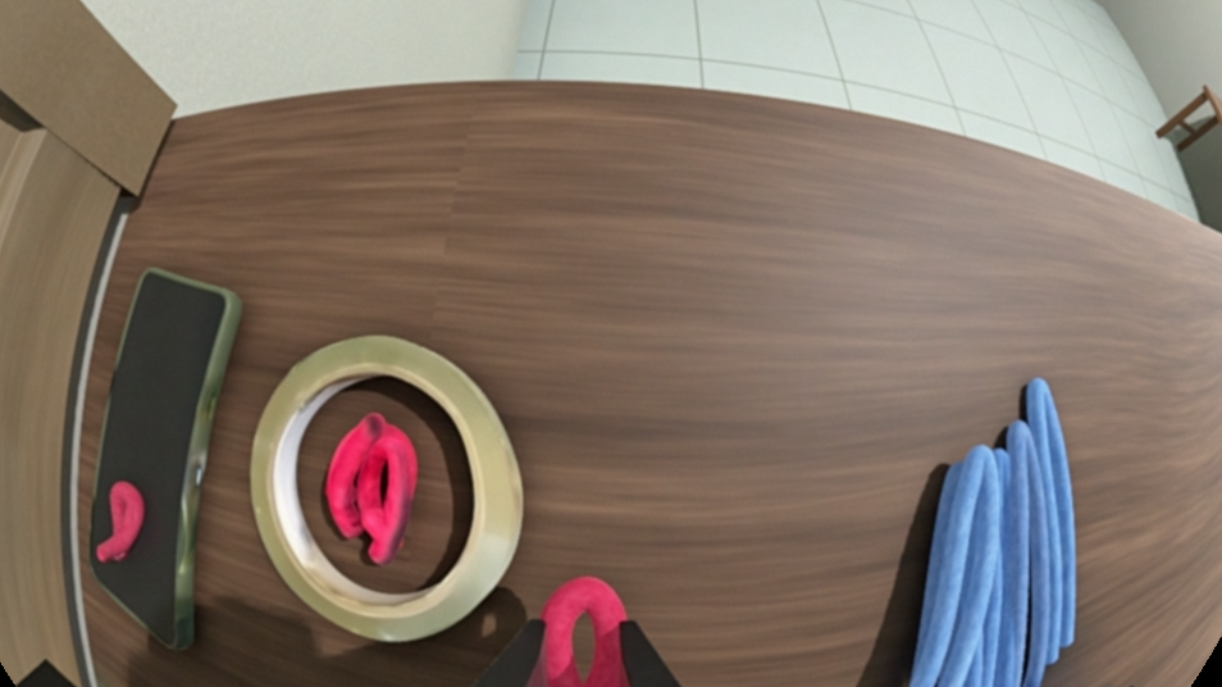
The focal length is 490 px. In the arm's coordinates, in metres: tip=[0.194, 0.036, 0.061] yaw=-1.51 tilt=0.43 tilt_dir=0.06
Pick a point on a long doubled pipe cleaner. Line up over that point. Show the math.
Long doubled pipe cleaner: at (1054, 458)
Where the gripper would land: (586, 590)
Error right in the image ≈ 0.203 m
Error up in the image ≈ 0.022 m
Image right, in the arm's axes = (cos(yaw), sin(yaw)) = (cos(-1.51), sin(-1.51)) = (0.061, -0.998)
Image up, in the arm's axes = (-sin(yaw), cos(yaw)) = (0.998, 0.061)
Move = error right × image right + error up × image up = 0.203 × (0.061, -0.998) + 0.022 × (0.998, 0.061) = (0.034, -0.201) m
Goal = tip + move = (0.194, 0.036) + (0.034, -0.201) = (0.228, -0.165) m
Distance to move = √(0.034² + (-0.201)²) = 0.204 m
Lined up before moving (within 0.02 m)? 0.204 ≥ 0.02, so no
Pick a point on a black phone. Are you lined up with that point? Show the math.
Black phone: at (183, 354)
Where the gripper would land: (586, 590)
Error right in the image ≈ -0.168 m
Error up in the image ≈ 0.070 m
Image right, in the arm's axes = (cos(yaw), sin(yaw)) = (cos(-1.51), sin(-1.51)) = (0.061, -0.998)
Image up, in the arm's axes = (-sin(yaw), cos(yaw)) = (0.998, 0.061)
Move = error right × image right + error up × image up = -0.168 × (0.061, -0.998) + 0.070 × (0.998, 0.061) = (0.060, 0.172) m
Goal = tip + move = (0.194, 0.036) + (0.060, 0.172) = (0.254, 0.208) m
Distance to move = √(0.060² + 0.172²) = 0.182 m
Lined up (within 0.02 m)? 0.182 ≥ 0.02, so no
